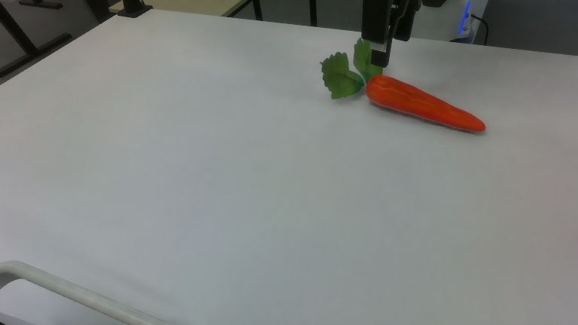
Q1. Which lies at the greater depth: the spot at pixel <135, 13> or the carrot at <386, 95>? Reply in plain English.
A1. When the spot at pixel <135, 13> and the carrot at <386, 95> are compared by camera distance, the farther is the spot at pixel <135, 13>.

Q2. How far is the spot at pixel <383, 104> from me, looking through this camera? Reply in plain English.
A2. The image puts the spot at pixel <383, 104> at a depth of 46.4 cm.

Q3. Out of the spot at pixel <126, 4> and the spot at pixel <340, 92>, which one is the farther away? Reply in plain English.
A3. Of the two, the spot at pixel <126, 4> and the spot at pixel <340, 92>, the farther is the spot at pixel <126, 4>.

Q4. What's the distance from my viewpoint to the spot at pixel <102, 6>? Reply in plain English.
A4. The distance between the lens and the spot at pixel <102, 6> is 155.2 cm.

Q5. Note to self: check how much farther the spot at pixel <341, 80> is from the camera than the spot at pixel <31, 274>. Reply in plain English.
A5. The extra depth of the spot at pixel <341, 80> over the spot at pixel <31, 274> is 30.2 cm.

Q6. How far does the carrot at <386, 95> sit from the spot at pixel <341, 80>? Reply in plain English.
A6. The spot at pixel <341, 80> and the carrot at <386, 95> sit about 7.2 cm from each other.

